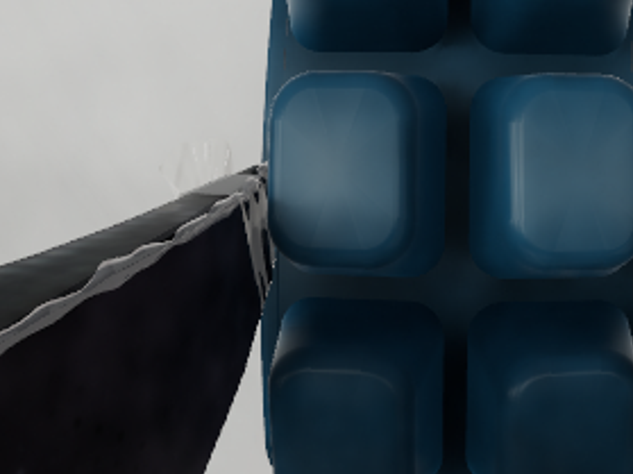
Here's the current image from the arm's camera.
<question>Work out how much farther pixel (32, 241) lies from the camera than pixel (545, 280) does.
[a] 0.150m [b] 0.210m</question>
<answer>[b] 0.210m</answer>
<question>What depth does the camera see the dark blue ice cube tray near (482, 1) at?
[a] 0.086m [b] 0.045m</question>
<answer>[a] 0.086m</answer>
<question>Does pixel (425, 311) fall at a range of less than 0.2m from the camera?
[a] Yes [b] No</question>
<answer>[a] Yes</answer>
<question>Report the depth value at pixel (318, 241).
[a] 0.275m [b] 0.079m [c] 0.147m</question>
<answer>[b] 0.079m</answer>
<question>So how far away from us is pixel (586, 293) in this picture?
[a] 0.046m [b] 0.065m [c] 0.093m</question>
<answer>[c] 0.093m</answer>
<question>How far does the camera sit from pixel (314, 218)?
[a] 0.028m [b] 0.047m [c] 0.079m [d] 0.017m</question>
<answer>[c] 0.079m</answer>
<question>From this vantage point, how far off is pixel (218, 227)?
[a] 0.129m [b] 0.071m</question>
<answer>[b] 0.071m</answer>
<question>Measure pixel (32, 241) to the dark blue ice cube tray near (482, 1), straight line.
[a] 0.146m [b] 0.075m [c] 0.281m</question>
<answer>[c] 0.281m</answer>
